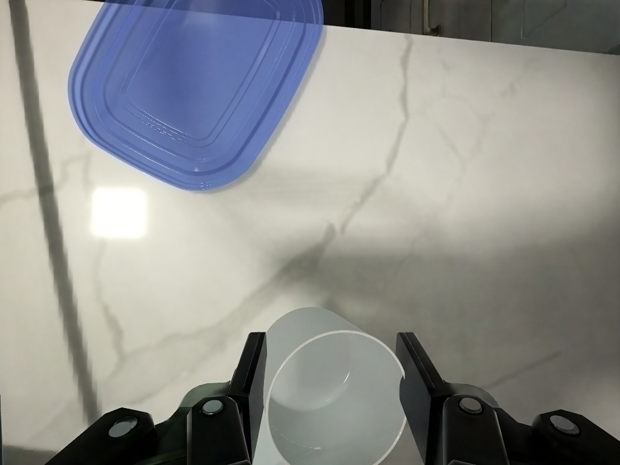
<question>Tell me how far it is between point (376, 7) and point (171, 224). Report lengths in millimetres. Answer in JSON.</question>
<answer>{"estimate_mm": 1053}</answer>
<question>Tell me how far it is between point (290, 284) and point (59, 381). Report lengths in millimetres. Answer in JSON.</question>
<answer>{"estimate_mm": 148}</answer>
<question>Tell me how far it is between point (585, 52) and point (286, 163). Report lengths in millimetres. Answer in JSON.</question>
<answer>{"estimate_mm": 243}</answer>
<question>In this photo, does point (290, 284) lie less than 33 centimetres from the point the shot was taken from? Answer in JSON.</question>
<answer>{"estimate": true}</answer>
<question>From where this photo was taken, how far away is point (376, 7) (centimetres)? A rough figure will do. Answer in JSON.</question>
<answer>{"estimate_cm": 102}</answer>
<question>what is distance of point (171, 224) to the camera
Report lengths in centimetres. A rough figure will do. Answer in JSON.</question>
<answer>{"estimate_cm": 22}</answer>
